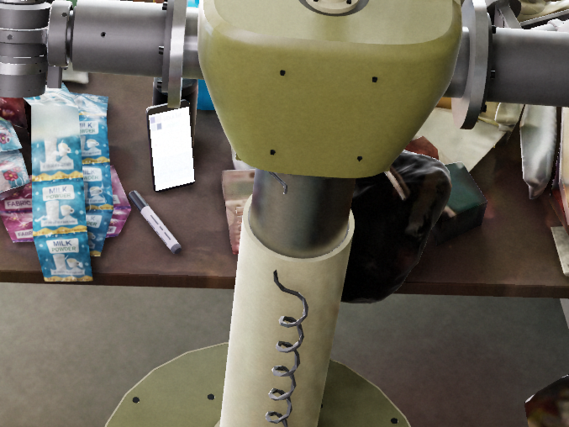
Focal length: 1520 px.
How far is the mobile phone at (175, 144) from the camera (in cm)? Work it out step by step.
Actual size ≈ 7.4 cm
Endpoints: (148, 147), (192, 143)
Size in the image = √((192 − 148)² + (147 − 143)²) = 44 px
Distance from the camera = focal length × actual size ÷ size in the image = 1520 × 7.4 ÷ 44 = 255.6 cm
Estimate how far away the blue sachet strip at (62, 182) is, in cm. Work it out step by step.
Actual size ≈ 8.2 cm
Endpoints: (32, 185), (83, 181)
Size in the image = √((83 − 32)² + (185 − 181)²) = 51 px
Distance from the camera = focal length × actual size ÷ size in the image = 1520 × 8.2 ÷ 51 = 244.4 cm
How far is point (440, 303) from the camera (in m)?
3.258
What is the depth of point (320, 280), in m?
2.120
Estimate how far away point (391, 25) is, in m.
1.803
